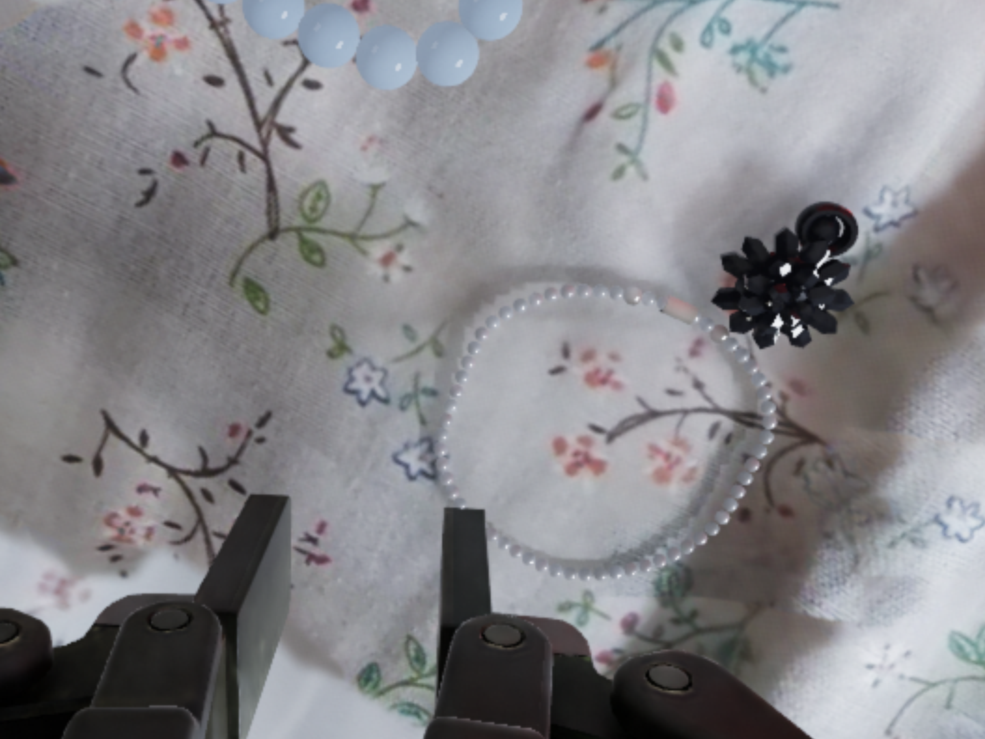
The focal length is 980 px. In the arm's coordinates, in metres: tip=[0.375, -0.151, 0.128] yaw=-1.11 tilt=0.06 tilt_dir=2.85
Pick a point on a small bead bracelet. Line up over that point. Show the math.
Small bead bracelet: at (687, 314)
Where the gripper would land: (391, 466)
Gap right in the picture: about 0.055 m
Gap up in the picture: about 0.034 m
Picture right, in the arm's axes = (cos(yaw), sin(yaw)) = (cos(-1.11), sin(-1.11)) = (0.445, -0.896)
Picture up, in the arm's axes = (-sin(yaw), cos(yaw)) = (0.896, 0.445)
Move = gap right * picture right + gap up * picture up = 0.055 * (0.445, -0.896) + 0.034 * (0.896, 0.445) = (0.055, -0.034) m
Target = tip + move = (0.375, -0.151) + (0.055, -0.034) = (0.430, -0.185) m
Distance to move = sqrt(0.055^2 + (-0.034)^2) = 0.065 m
Lined up before moving (within 0.02 m)? 0.065 >= 0.02, so no
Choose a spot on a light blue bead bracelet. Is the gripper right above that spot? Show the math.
Light blue bead bracelet: at (334, 34)
Where the gripper would land: (391, 466)
Gap right in the picture: about -0.012 m
Gap up in the picture: about 0.082 m
Picture right, in the arm's axes = (cos(yaw), sin(yaw)) = (cos(-1.11), sin(-1.11)) = (0.445, -0.896)
Picture up, in the arm's axes = (-sin(yaw), cos(yaw)) = (0.896, 0.445)
Move = gap right * picture right + gap up * picture up = -0.012 * (0.445, -0.896) + 0.082 * (0.896, 0.445) = (0.068, 0.047) m
Target = tip + move = (0.375, -0.151) + (0.068, 0.047) = (0.443, -0.104) m
Distance to move = sqrt(0.068^2 + 0.047^2) = 0.083 m
Lined up (within 0.02 m)? 0.083 >= 0.02, so no
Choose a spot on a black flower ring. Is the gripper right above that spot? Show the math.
Black flower ring: at (765, 299)
Where the gripper would land: (391, 466)
Gap right in the picture: about 0.067 m
Gap up in the picture: about 0.039 m
Picture right, in the arm's axes = (cos(yaw), sin(yaw)) = (cos(-1.11), sin(-1.11)) = (0.445, -0.896)
Picture up, in the arm's axes = (-sin(yaw), cos(yaw)) = (0.896, 0.445)
Move = gap right * picture right + gap up * picture up = 0.067 * (0.445, -0.896) + 0.039 * (0.896, 0.445) = (0.065, -0.043) m
Target = tip + move = (0.375, -0.151) + (0.065, -0.043) = (0.440, -0.194) m
Distance to move = sqrt(0.065^2 + (-0.043)^2) = 0.078 m
Lined up (within 0.02 m)? 0.078 >= 0.02, so no
